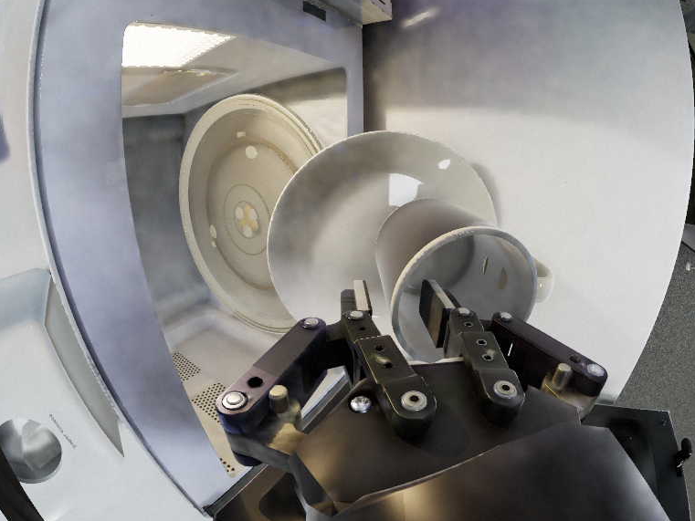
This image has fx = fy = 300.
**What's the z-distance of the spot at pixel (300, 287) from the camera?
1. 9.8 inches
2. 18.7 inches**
1

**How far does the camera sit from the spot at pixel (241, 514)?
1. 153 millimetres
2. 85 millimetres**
1

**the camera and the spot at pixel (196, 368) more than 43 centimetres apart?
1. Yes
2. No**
2

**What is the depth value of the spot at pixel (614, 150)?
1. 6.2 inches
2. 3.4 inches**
1

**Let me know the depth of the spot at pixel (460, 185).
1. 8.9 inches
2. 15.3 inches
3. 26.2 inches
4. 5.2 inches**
1

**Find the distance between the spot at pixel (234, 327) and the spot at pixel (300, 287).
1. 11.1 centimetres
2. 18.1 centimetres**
2

